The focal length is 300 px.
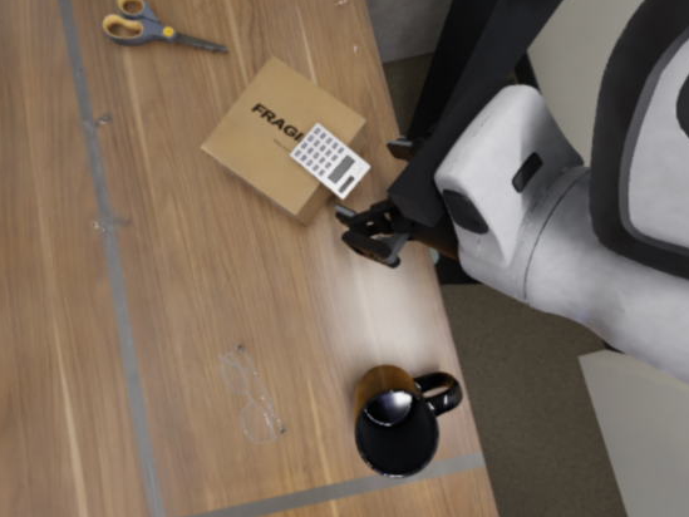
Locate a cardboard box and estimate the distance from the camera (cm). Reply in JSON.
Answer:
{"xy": [277, 89], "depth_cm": 38.3}

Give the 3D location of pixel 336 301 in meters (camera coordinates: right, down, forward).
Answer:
(-0.009, 0.063, 0.445)

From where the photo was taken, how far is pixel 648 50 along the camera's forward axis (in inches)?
3.47

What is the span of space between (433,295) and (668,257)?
0.344m

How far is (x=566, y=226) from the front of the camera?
0.470 feet

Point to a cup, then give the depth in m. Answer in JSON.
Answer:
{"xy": [379, 424], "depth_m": 0.421}

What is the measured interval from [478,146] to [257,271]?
37.5 cm

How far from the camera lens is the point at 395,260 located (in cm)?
25.6

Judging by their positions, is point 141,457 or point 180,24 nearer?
point 141,457

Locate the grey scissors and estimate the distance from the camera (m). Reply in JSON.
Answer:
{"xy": [142, 21], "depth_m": 0.481}

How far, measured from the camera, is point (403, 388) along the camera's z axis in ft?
1.085

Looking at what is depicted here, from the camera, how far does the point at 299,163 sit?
368 millimetres

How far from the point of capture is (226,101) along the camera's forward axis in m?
0.480

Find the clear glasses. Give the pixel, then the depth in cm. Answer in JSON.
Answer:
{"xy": [256, 418], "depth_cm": 40.7}

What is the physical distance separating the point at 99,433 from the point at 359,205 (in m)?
0.498

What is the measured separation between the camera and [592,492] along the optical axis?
1193 millimetres

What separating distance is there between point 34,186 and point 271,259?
38.7cm

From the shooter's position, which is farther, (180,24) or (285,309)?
(180,24)

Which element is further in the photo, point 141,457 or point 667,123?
point 141,457

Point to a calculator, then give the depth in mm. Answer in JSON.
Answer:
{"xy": [347, 168], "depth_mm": 368}

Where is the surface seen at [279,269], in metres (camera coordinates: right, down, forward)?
(-0.096, 0.015, 0.453)

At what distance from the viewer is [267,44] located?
48.6 centimetres
